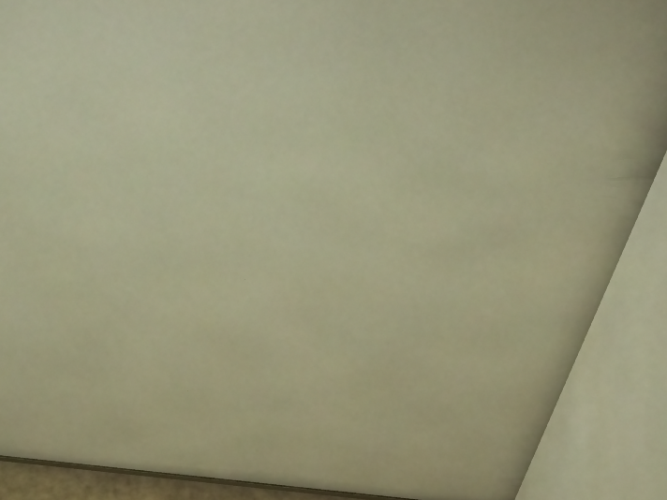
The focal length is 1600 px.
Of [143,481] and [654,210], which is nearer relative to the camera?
[654,210]

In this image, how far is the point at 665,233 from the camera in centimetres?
264.7

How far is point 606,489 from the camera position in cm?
286.0

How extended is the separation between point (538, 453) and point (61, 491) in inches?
44.10

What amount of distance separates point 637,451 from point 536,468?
0.896 metres

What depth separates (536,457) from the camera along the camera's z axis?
3.567 metres

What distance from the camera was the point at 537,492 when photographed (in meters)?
3.508

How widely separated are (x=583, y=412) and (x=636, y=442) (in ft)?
1.467

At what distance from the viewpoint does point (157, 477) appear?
3.792 metres

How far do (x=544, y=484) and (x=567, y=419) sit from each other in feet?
0.739

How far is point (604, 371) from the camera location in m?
2.982

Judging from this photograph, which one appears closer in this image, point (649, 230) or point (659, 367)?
point (659, 367)

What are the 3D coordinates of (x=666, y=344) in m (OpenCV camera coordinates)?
(0.534, 0.151, 2.561)

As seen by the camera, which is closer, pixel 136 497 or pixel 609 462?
pixel 609 462

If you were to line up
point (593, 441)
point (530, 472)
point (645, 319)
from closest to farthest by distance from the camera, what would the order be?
point (645, 319), point (593, 441), point (530, 472)

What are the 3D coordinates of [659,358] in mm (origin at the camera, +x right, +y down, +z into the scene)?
(530, 176, 2592)

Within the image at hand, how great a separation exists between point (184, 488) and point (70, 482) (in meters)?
0.267

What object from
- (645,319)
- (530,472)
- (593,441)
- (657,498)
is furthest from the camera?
(530,472)

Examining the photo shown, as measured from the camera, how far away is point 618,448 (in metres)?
2.804

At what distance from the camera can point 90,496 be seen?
147.68 inches

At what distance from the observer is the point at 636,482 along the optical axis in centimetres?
265.2

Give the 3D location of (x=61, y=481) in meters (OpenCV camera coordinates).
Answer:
(-0.643, 0.548, 3.766)

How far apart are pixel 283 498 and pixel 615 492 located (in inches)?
47.05
